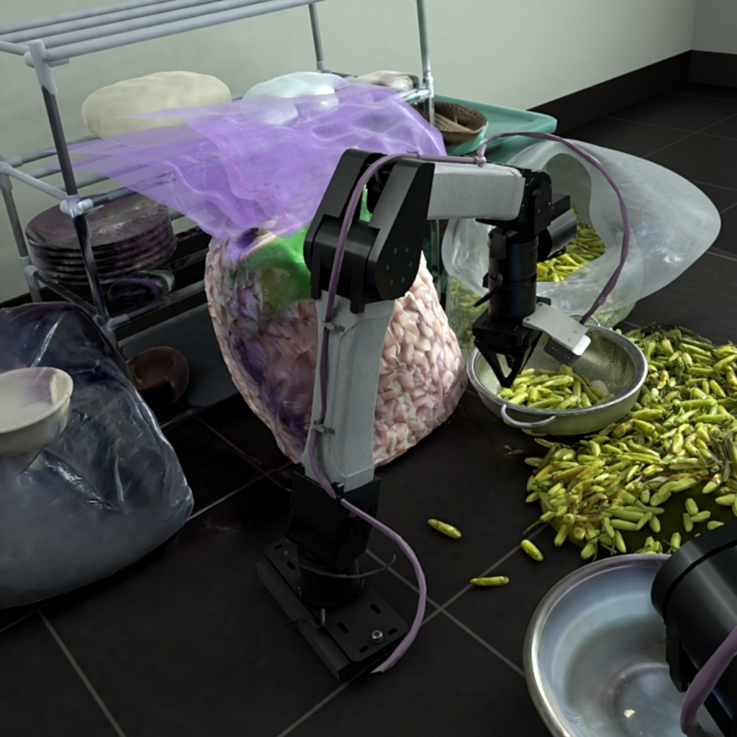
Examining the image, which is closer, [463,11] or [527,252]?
[527,252]

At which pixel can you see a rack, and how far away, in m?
(28, 31), 1.038 m

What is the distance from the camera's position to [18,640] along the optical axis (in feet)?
2.94

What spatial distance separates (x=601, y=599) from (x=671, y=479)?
0.20 metres

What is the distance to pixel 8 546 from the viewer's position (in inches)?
34.02

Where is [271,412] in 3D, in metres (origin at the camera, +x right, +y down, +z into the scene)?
(-0.130, 0.058, 1.067)

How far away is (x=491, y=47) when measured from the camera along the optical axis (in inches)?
78.45

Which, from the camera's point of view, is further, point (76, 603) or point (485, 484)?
point (485, 484)

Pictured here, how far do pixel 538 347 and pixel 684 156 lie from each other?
109.0 cm

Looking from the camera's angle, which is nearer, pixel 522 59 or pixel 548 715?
pixel 548 715

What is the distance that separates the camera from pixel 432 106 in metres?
1.32

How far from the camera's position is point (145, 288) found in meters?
1.07

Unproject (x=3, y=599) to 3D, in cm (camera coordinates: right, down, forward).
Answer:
(-39.7, 25.1, 86.7)

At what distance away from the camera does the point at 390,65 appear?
1803 millimetres

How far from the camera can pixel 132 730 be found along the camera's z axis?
0.79 meters

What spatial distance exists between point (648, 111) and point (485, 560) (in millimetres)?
1893

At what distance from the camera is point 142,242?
3.657ft

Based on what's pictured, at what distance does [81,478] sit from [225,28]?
974 mm
